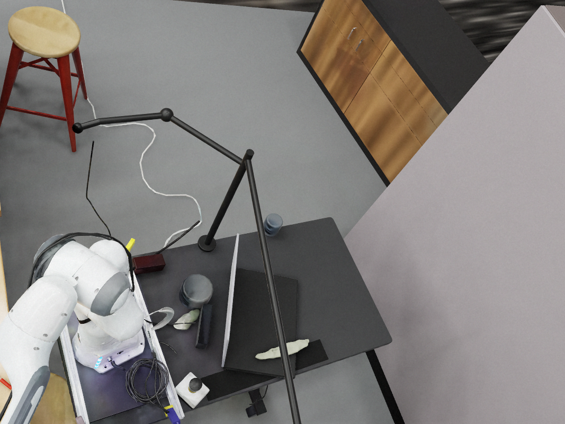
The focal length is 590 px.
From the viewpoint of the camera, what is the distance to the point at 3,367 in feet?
3.840

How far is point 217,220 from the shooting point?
6.781ft

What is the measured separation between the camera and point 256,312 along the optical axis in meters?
2.114

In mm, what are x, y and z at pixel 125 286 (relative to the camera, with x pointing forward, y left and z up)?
(1282, 341, -163)

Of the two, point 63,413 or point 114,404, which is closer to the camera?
point 114,404

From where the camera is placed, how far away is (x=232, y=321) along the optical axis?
81.30 inches

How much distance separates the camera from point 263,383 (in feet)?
6.566

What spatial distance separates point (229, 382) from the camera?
196.0 centimetres

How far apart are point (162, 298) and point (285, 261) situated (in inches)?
19.83

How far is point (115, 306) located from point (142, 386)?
2.233ft

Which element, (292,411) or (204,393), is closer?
(292,411)

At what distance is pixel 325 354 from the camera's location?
2132 millimetres

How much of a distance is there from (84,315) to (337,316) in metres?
0.976

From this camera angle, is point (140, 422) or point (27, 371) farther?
point (140, 422)

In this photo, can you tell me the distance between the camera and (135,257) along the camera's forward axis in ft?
6.674

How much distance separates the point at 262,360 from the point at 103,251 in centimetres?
85.6

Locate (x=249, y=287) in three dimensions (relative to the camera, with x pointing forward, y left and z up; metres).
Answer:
(2.161, 0.120, -0.276)
